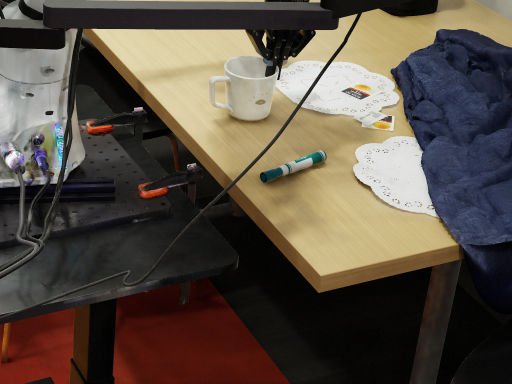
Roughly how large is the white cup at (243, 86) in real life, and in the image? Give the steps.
Actual size: about 11.6 cm
Endpoints: (209, 79), (273, 93)
Size in pixels = sqrt((273 - 209)^2 + (93 - 79)^2) = 66 px
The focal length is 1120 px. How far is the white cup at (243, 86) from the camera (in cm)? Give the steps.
Distance from the camera = focal length * actual size / size in pixels = 1120 * 11.6 / 66 = 196.8 cm
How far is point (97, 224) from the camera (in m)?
1.586
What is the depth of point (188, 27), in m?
1.068
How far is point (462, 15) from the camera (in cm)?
249.1
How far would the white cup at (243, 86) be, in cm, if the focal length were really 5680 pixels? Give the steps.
Distance from the camera = focal length * actual size / size in pixels = 5680 * 11.6 / 66 = 998.3 cm
